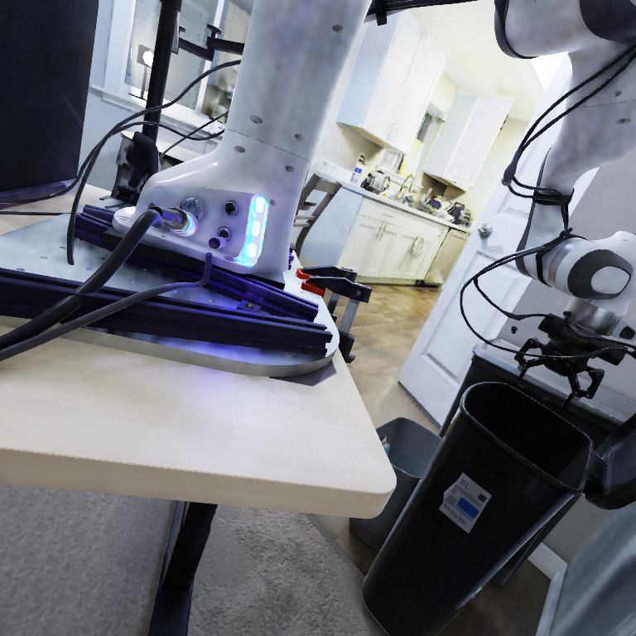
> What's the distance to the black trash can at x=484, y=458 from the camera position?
The depth of the black trash can at x=484, y=458 is 69.7 centimetres.
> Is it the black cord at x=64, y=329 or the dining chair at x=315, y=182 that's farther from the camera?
Of the black cord at x=64, y=329 and the dining chair at x=315, y=182, the one farther from the camera is the dining chair.
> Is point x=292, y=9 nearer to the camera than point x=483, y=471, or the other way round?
Of point x=483, y=471 and point x=292, y=9, the camera is closer to point x=292, y=9.
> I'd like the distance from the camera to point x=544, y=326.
The range from the camera to point x=544, y=326 is 66.9 centimetres.
